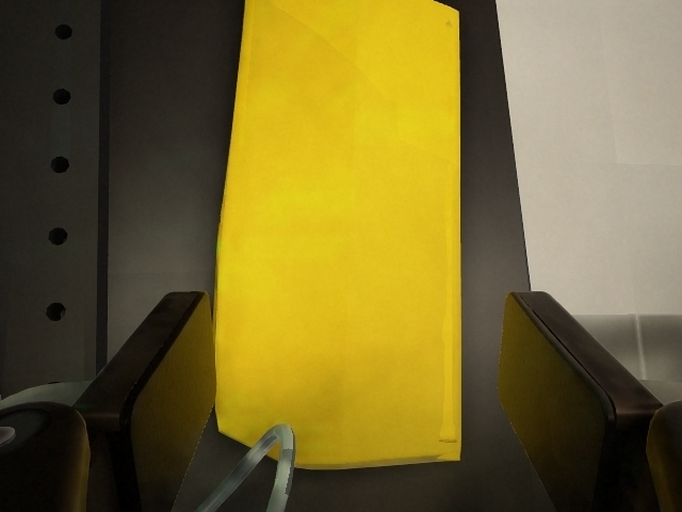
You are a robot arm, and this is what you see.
What's the depth of point (x=120, y=212) in this frame? Answer in a sentence.
I'd say 19.4 cm.

Checking: how far is point (x=63, y=49) from my camera right now? Tell me briefly.
Roughly 19.0 cm.

Find the depth of point (x=668, y=117). Tell me briefly.
Somewhere near 109.2 cm.

Estimate how far from the lens point (x=343, y=324) is. Tell me briefly.
Roughly 18.0 cm.

Give me the depth of point (x=384, y=320). Answer in a sentence.
Point (x=384, y=320) sits about 18.5 cm away.

How much distance separates the camera from point (x=194, y=437)? Tell me briefly.
Roughly 8.3 cm from the viewpoint.

